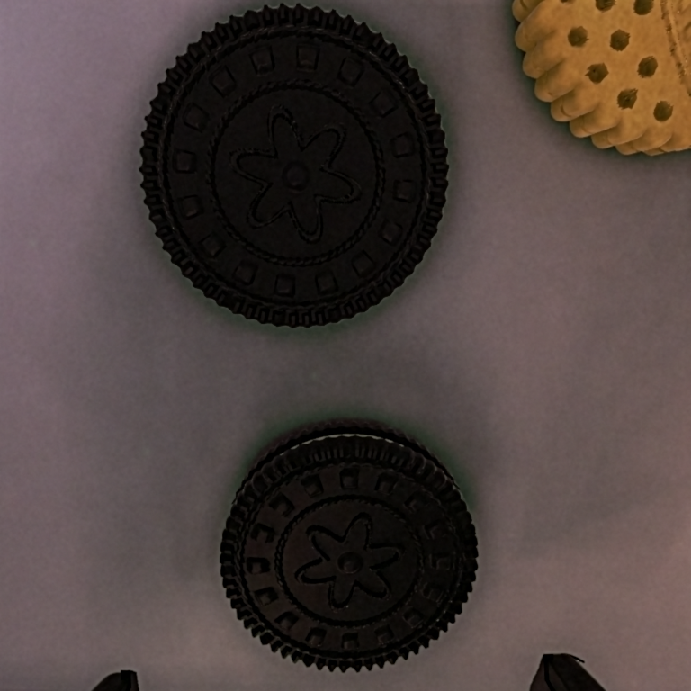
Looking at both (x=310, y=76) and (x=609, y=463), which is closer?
(x=310, y=76)

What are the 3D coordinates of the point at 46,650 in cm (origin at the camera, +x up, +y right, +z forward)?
(-6.7, -6.5, 11.3)

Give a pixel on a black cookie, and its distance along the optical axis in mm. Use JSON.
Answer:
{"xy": [383, 558], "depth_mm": 97}

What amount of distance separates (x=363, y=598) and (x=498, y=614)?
35mm

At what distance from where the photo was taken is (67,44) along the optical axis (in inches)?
3.43

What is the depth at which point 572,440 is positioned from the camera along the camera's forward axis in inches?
4.16

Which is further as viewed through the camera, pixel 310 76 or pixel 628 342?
pixel 628 342

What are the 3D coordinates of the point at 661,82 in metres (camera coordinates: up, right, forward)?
(0.041, 0.049, 0.080)

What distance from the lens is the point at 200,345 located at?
0.325 feet

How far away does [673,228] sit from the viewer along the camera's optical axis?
0.317 feet

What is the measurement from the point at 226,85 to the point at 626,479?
0.347 feet

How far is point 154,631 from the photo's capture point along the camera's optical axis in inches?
4.44

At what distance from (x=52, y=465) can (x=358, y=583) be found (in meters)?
0.07

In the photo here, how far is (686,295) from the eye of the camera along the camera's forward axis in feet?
0.33

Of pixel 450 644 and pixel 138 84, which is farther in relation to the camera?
pixel 450 644

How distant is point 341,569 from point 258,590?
1.6 centimetres

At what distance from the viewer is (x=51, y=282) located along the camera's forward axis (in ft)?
0.31

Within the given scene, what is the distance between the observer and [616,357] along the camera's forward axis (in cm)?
10.2
